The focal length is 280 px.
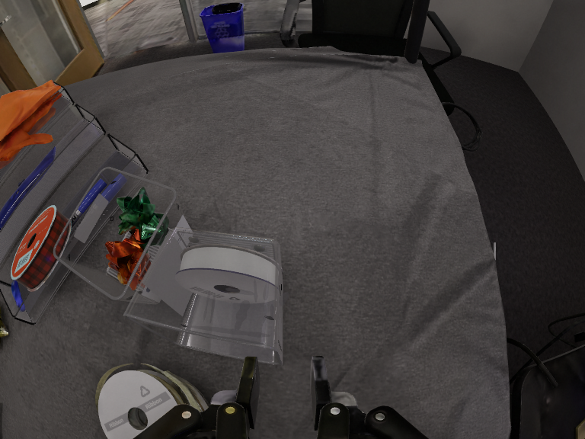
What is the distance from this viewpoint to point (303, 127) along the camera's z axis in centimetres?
34.5

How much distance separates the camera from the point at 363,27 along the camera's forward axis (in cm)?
94.8

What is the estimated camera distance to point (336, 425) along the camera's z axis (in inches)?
3.52

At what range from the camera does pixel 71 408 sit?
0.187 m

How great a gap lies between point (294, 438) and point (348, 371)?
77 millimetres

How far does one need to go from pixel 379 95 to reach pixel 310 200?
0.213 metres

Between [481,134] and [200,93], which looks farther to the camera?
[481,134]

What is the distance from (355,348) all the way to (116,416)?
21.5 centimetres

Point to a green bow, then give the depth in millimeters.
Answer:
(130,206), 231 millimeters

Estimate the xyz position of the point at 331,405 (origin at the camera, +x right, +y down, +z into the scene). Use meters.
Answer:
(0.017, 0.079, 0.101)

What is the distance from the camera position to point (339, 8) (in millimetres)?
870

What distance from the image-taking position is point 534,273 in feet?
3.101

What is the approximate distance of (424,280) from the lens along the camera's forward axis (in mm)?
253

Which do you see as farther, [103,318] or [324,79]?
[324,79]

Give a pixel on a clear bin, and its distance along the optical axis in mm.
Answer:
[215,282], 164 mm

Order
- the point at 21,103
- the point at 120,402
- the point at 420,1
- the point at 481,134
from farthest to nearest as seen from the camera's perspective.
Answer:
the point at 481,134
the point at 420,1
the point at 21,103
the point at 120,402

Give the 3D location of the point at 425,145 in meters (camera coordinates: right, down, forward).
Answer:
(0.173, -0.097, 0.332)

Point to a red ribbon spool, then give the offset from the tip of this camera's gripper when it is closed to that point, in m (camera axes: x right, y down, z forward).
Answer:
[33,249], offset (-0.261, -0.054, 0.058)

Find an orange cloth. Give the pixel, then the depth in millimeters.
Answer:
(14, 128), 222 millimeters

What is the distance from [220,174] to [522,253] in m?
1.346

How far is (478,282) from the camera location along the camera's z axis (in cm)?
24.8

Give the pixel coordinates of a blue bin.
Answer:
(231,24)
